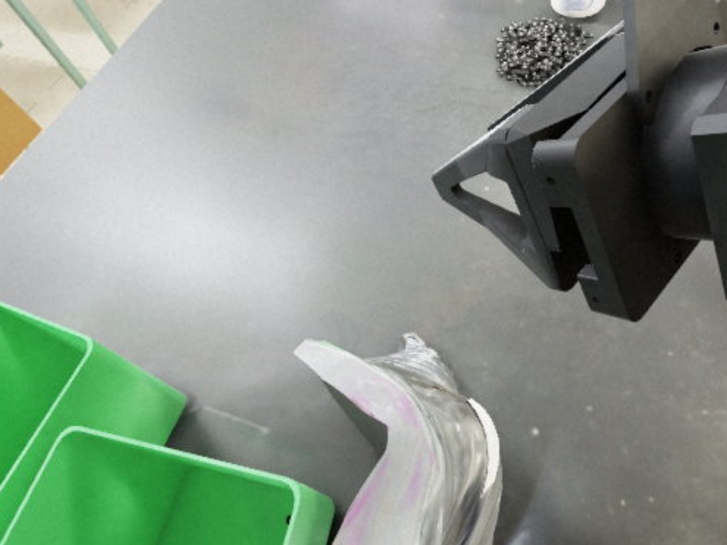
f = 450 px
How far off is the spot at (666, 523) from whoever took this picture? 44.9 cm
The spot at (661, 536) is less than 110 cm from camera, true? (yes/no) Yes
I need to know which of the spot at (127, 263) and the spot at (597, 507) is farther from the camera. The spot at (127, 263)
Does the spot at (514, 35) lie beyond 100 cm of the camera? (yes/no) No
